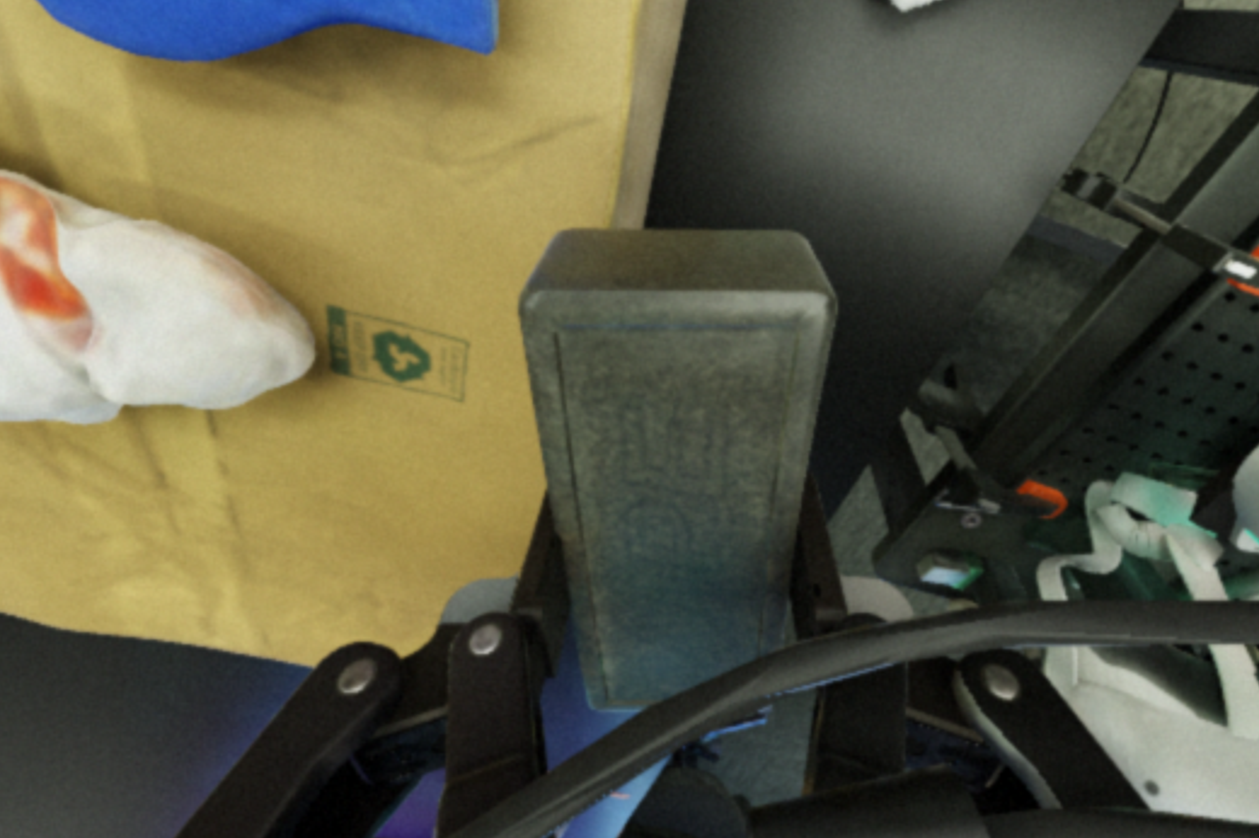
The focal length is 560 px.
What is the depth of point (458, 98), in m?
0.165
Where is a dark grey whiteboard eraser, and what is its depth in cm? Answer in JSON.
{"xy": [642, 340], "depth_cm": 8.9}
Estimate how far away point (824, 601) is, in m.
0.100
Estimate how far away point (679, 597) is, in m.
0.123
